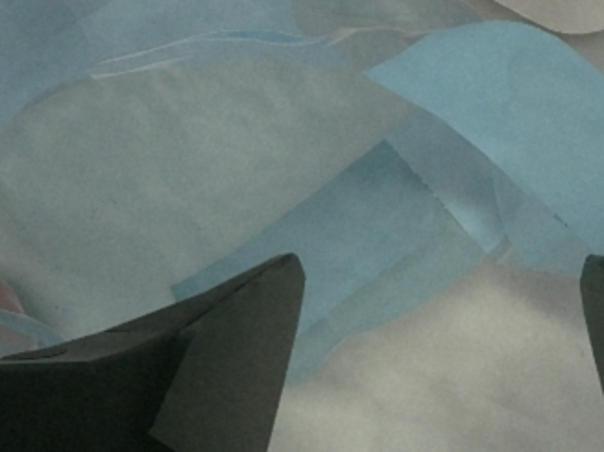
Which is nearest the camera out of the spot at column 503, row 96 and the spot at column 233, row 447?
the spot at column 233, row 447
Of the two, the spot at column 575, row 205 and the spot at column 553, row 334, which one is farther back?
the spot at column 553, row 334
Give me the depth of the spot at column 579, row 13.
31 cm
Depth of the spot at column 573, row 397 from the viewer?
32 cm
